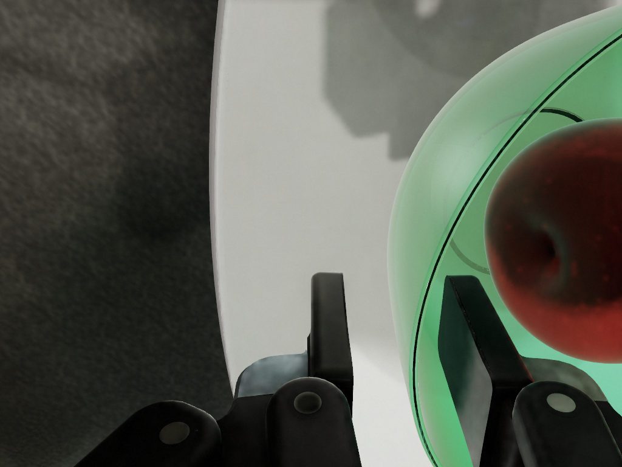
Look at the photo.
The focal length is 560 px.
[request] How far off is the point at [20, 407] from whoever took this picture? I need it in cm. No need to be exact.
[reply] Looks like 105 centimeters.
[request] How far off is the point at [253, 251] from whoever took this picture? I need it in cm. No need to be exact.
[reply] Looks like 20 centimeters.
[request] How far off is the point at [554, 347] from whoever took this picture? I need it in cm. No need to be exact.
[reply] Looks like 17 centimeters.
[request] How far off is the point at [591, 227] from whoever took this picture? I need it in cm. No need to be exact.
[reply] Looks like 15 centimeters.
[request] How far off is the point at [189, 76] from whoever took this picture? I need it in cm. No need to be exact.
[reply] Looks like 88 centimeters.
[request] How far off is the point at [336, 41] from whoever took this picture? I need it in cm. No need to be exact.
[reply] Looks like 17 centimeters.
